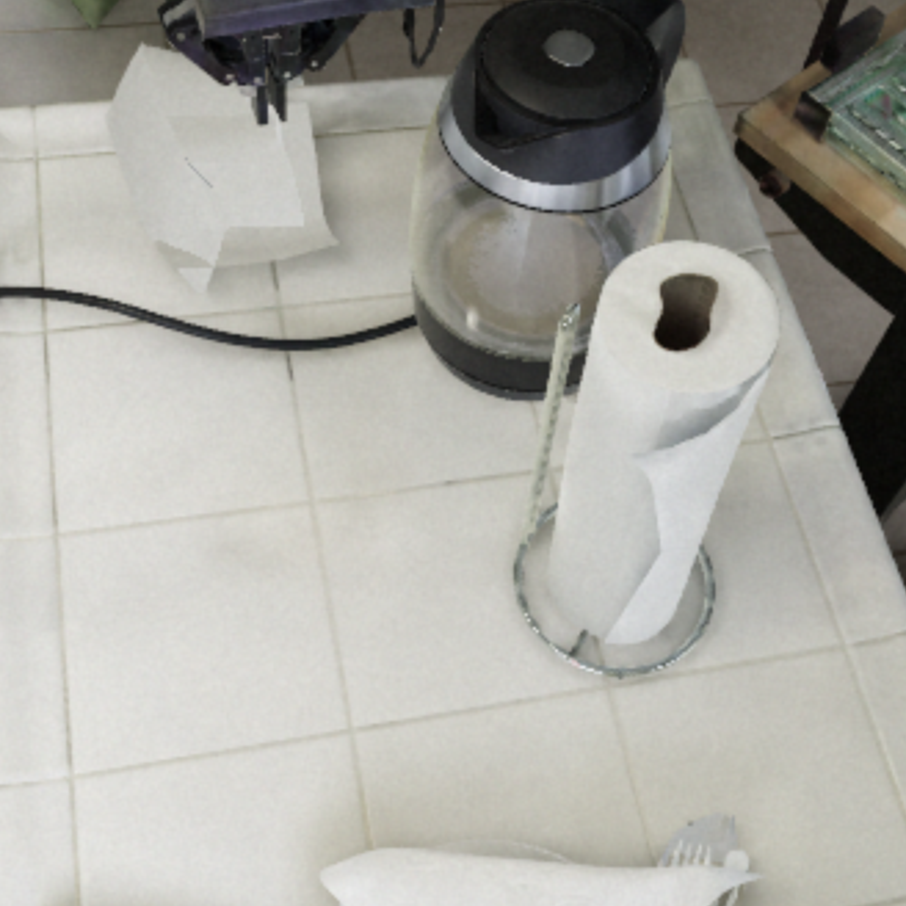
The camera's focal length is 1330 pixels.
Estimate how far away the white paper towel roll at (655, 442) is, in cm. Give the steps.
True size ≈ 8.3 cm
Edge pixels: (574, 410), (729, 471)
Apparent size = sqrt((729 - 574)^2 + (471 - 410)^2) = 167 px
Distance from the camera = focal length * true size / apparent size = 1330 * 8.3 / 167 = 66.1 cm
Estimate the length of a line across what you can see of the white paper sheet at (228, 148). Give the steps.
True size ≈ 14.7 cm
Edge pixels: (127, 184), (308, 120)
Apparent size = sqrt((308 - 127)^2 + (184 - 120)^2) = 192 px
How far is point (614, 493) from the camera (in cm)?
65.6
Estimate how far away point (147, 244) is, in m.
0.929
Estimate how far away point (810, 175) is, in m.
1.319
